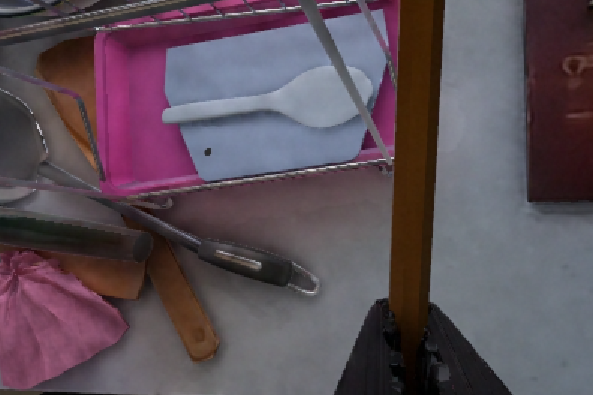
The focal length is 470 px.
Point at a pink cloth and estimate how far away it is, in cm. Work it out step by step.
Position in the image: (66, 329)
Opposite edges: (8, 251), (72, 366)
Size in the image = √((72 − 8)² + (366 − 251)²) = 132 px
Physical size ≈ 11.8 cm
Distance = focal length × physical size ÷ size in the image = 470 × 11.8 ÷ 132 = 42.0 cm
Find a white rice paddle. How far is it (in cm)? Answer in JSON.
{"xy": [316, 106], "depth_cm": 36.6}
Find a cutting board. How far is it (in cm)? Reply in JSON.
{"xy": [232, 135], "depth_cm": 37.4}
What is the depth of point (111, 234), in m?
0.381
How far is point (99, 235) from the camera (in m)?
0.381
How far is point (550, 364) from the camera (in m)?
0.353
